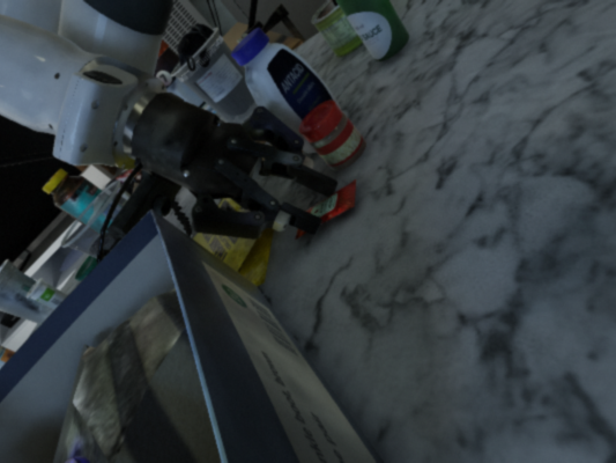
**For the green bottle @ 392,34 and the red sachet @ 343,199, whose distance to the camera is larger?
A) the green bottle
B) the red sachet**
A

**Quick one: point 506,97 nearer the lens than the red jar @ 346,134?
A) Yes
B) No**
A

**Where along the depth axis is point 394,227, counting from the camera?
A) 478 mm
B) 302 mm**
B

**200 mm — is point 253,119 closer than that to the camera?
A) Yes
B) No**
B

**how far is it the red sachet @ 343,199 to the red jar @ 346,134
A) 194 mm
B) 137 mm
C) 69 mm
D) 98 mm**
C

